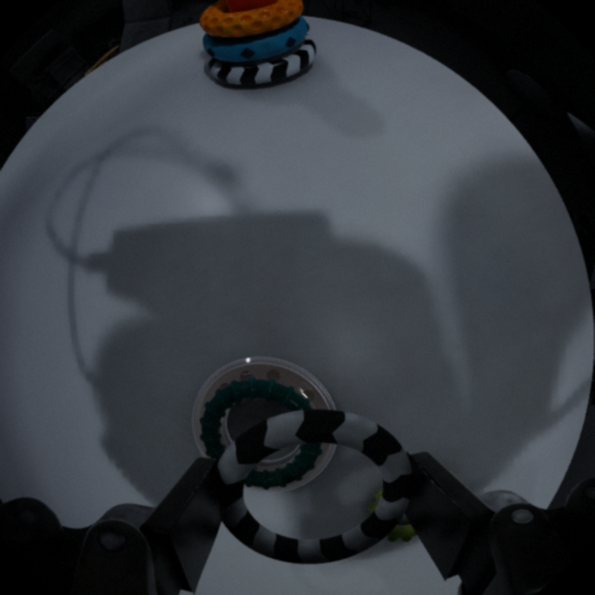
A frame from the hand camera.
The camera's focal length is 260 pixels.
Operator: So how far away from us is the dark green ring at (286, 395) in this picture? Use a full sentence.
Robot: As far as I can tell, the dark green ring at (286, 395) is 11.5 centimetres from the camera.
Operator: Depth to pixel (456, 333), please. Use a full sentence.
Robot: The camera sees pixel (456, 333) at a depth of 14.9 centimetres.
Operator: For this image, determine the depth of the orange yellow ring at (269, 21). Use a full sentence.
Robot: The distance between the camera and the orange yellow ring at (269, 21) comes out to 11.6 centimetres.
